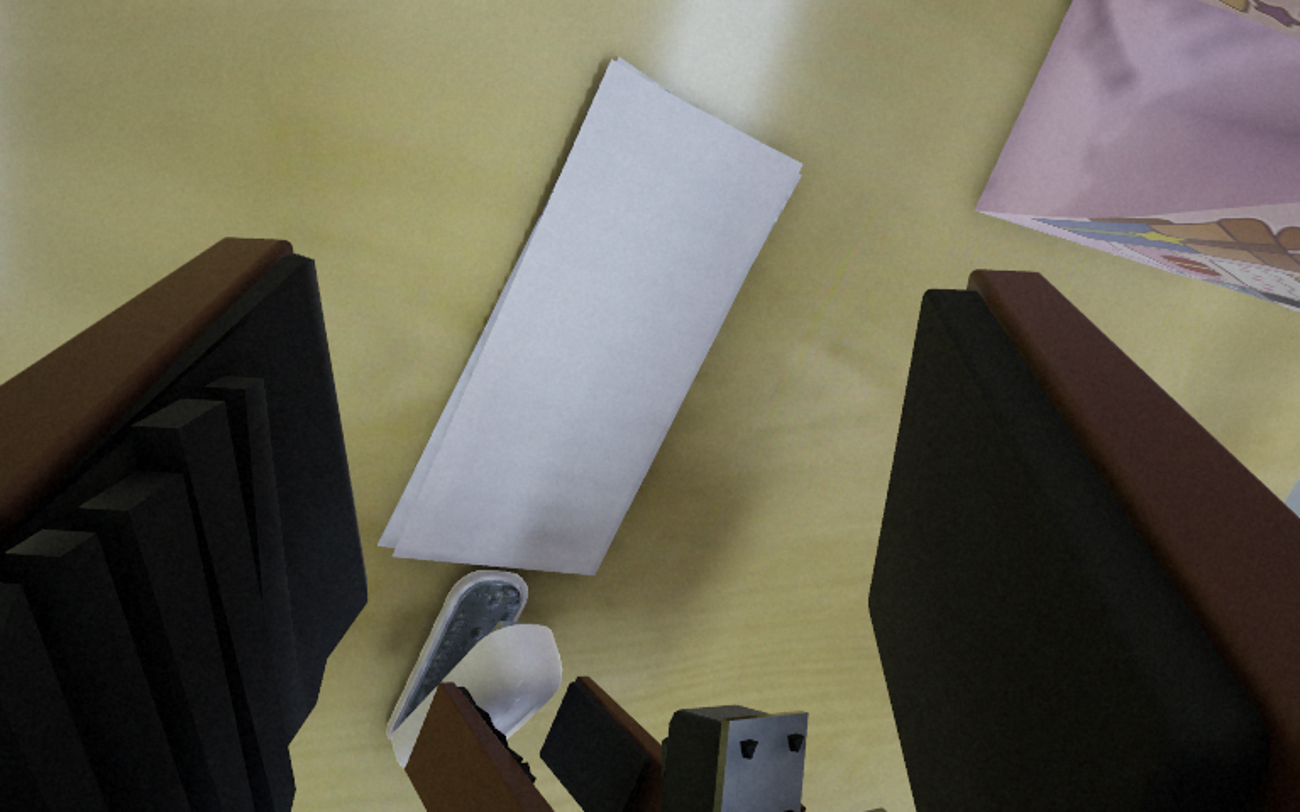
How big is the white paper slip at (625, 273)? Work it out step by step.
Physical span ~ 13.6 cm
Edge pixels: (480, 564), (706, 113)
Span in the image = sqrt((706 - 480)**2 + (564 - 113)**2) = 504 px
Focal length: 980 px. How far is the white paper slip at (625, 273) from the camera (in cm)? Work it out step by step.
Distance = focal length * physical span / span in the image = 980 * 13.6 / 504 = 26.4 cm
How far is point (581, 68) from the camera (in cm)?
22.4
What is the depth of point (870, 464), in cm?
36.4
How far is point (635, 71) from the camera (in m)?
0.229
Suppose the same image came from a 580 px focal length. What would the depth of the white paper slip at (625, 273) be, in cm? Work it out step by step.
Distance = focal length * physical span / span in the image = 580 * 13.6 / 504 = 15.7 cm
